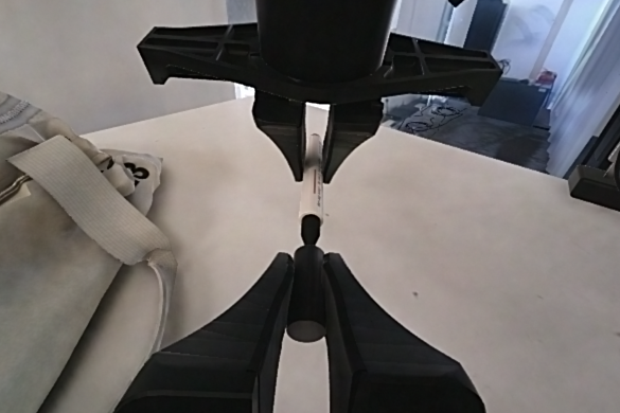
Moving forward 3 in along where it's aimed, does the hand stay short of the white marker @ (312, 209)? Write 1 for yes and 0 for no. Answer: 0
